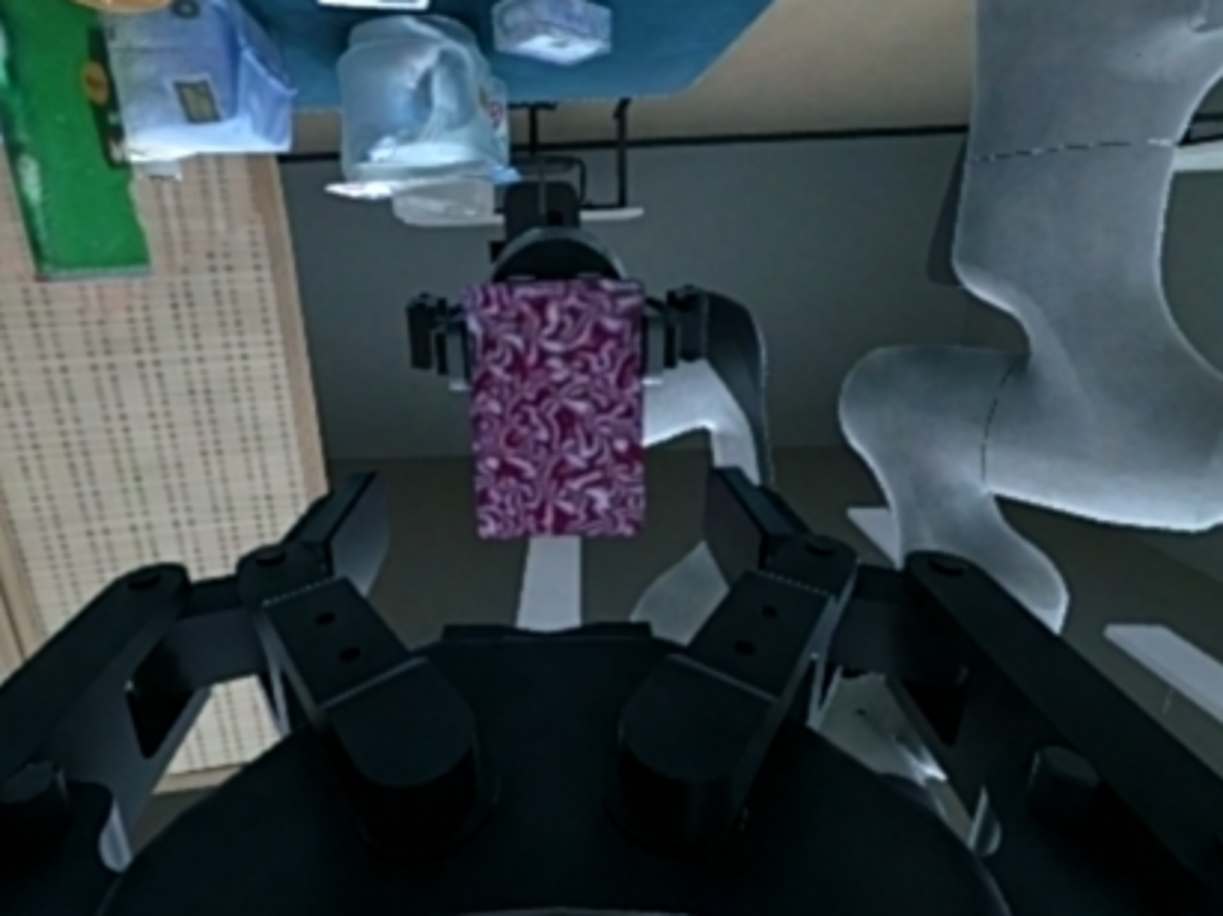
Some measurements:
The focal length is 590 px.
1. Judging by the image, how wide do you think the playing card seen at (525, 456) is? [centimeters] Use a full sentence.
The estimated width of the playing card seen at (525, 456) is 5.7 centimetres.
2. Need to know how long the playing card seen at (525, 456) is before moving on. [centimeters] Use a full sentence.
The length of the playing card seen at (525, 456) is about 8.6 centimetres.
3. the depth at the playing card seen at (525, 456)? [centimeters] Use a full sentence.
Along the camera's viewing axis, the playing card seen at (525, 456) is 20.0 centimetres out.
